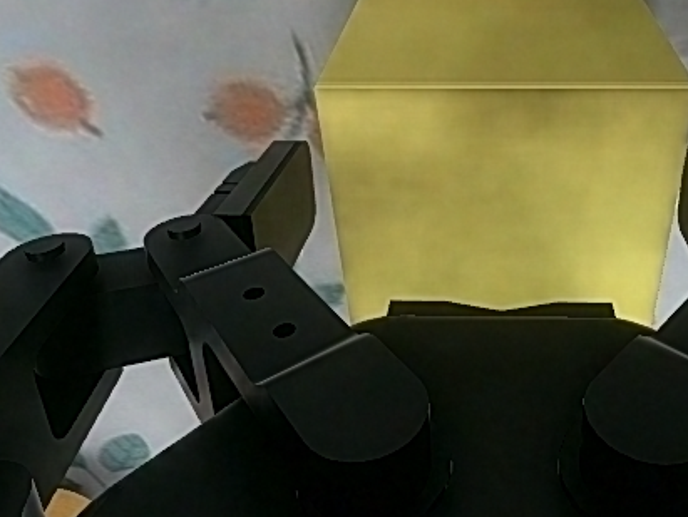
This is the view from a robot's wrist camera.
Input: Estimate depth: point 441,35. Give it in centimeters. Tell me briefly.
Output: Somewhere near 12.9 centimeters.
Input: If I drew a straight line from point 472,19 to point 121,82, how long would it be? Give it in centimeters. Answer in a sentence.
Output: The distance is about 11.9 centimeters.
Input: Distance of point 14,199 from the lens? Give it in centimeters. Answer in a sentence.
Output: It's 25.0 centimeters away.
